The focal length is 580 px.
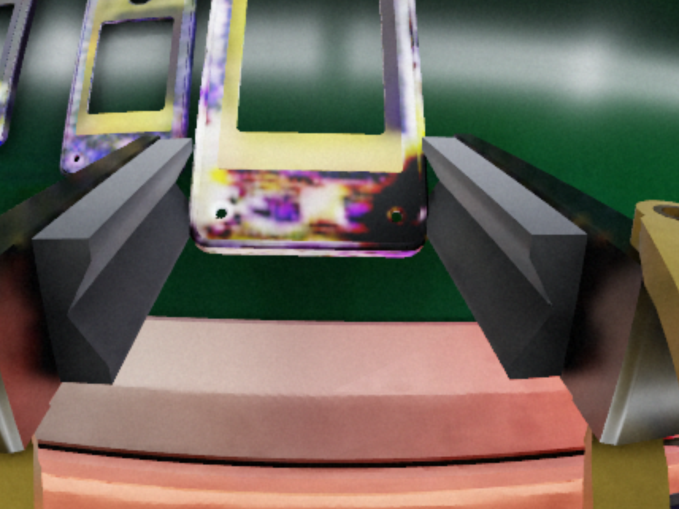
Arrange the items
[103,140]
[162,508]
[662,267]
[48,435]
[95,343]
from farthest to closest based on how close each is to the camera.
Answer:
[103,140], [48,435], [162,508], [95,343], [662,267]

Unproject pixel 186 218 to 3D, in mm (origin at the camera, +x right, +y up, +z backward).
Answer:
(-33, 8, -123)

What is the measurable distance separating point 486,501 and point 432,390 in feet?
0.260

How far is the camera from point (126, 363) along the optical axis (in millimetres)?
195

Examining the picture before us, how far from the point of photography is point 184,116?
0.219 metres

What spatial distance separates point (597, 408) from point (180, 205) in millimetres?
94

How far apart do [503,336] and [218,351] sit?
0.459ft

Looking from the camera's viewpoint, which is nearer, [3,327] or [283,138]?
[3,327]

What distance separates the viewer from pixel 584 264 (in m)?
0.067

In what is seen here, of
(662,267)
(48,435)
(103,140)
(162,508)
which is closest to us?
(662,267)

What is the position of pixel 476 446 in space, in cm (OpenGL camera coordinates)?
(4.9, -6.8, -19.7)

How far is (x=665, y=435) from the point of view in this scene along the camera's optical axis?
0.061 meters

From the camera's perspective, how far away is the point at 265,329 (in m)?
0.202

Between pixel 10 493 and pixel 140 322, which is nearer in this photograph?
pixel 10 493

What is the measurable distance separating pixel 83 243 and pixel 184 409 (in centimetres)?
14.4

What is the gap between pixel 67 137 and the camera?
21.5 centimetres

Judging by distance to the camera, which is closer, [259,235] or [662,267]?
[662,267]

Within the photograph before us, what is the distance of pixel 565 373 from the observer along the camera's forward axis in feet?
0.236

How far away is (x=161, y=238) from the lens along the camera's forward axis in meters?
0.105

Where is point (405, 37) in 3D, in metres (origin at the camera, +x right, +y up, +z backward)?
(0.017, 0.054, -0.138)

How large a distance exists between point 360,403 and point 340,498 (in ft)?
0.257

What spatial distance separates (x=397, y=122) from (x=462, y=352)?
103 mm

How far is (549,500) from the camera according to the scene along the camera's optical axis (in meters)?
0.122
